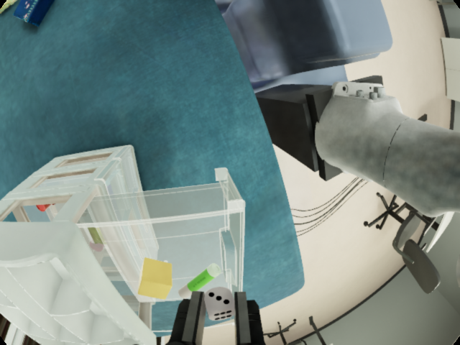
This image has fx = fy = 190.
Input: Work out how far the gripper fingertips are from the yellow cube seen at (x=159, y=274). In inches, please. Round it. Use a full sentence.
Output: The yellow cube seen at (x=159, y=274) sits 4 in from the gripper's fingertips.
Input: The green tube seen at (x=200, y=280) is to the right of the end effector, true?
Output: nope
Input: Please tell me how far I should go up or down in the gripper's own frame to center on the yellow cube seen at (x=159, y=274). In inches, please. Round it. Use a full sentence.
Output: In the gripper's frame, the vertical correction needed to align with the yellow cube seen at (x=159, y=274) is 2 in down.
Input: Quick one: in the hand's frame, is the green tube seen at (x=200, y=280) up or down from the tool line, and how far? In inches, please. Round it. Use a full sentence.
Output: The up/down move of the end effector in its own frame that lines it up with the green tube seen at (x=200, y=280) is 3 in down.
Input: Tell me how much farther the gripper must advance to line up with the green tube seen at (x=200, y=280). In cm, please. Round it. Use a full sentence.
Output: The along-axis distance from the fingertips to the green tube seen at (x=200, y=280) works out to 9 cm.
